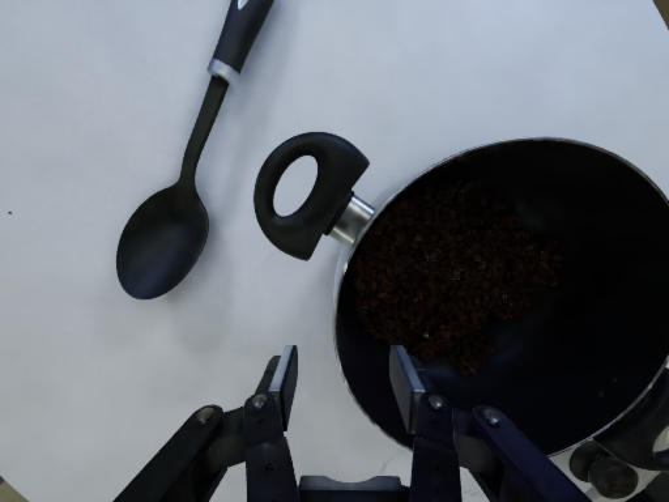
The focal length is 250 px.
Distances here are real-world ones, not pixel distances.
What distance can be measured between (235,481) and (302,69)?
1.630ft

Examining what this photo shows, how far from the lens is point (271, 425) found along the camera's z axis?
8.7 centimetres

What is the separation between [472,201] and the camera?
9.76 inches

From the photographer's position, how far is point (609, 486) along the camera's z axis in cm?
26.0

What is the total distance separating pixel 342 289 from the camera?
0.849ft

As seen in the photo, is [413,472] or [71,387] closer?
[413,472]

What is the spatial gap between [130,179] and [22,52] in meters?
0.138

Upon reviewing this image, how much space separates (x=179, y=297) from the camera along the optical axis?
10.90 inches

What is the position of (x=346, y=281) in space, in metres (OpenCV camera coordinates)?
(0.013, 0.033, 0.263)

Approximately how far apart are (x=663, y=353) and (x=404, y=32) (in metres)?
0.329

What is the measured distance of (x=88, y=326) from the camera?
283 millimetres

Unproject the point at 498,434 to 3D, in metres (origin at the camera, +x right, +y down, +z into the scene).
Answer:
(0.055, 0.062, 0.083)

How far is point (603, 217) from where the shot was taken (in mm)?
199

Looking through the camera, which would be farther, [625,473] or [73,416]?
[73,416]

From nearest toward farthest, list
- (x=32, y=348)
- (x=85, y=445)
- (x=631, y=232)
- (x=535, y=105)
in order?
(x=631, y=232) → (x=535, y=105) → (x=32, y=348) → (x=85, y=445)

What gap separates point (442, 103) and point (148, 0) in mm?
283

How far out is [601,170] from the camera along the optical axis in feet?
0.543
